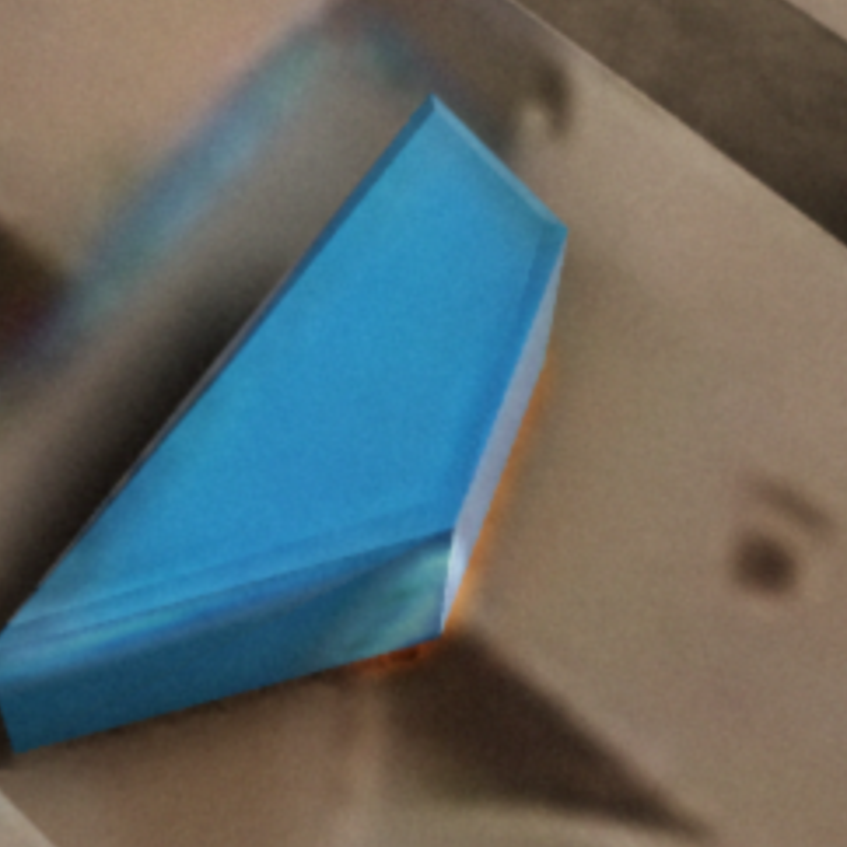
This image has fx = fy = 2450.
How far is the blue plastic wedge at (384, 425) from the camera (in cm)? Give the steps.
Actual span ~ 4.3 cm
Endpoints: (151, 717), (554, 213)
Apparent span = sqrt((554 - 151)**2 + (717 - 213)**2) = 645 px
Distance from the camera = focal length * actual span / apparent span = 2450 * 4.3 / 645 = 16.3 cm
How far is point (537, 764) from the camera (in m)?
0.169
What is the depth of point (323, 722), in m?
0.171
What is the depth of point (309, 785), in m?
0.169
